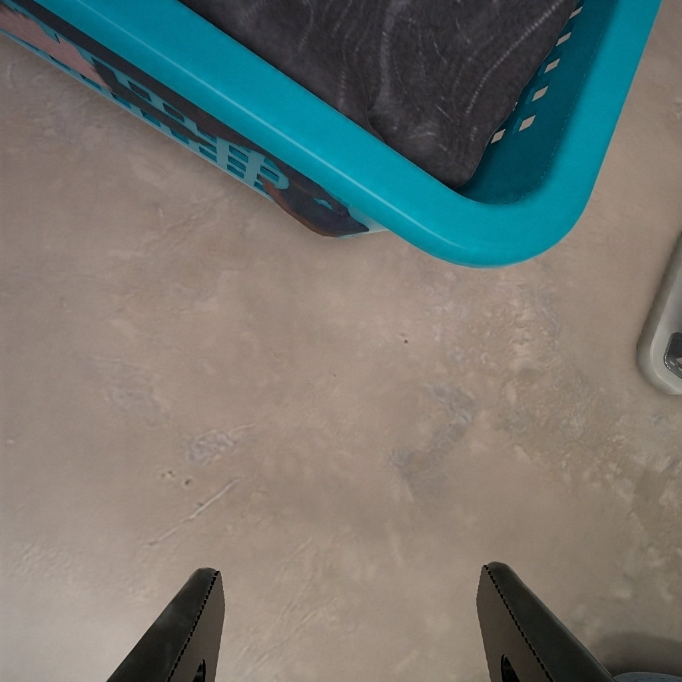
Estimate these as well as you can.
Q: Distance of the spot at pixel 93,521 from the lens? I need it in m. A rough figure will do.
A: 0.17 m
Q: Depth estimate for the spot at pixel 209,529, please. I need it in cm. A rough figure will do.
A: 19 cm
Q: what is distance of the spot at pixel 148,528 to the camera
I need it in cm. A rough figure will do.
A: 18 cm
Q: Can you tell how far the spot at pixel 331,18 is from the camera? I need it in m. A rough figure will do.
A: 0.12 m
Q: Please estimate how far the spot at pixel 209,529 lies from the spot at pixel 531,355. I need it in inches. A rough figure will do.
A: 7 in
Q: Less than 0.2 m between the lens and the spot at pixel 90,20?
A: yes
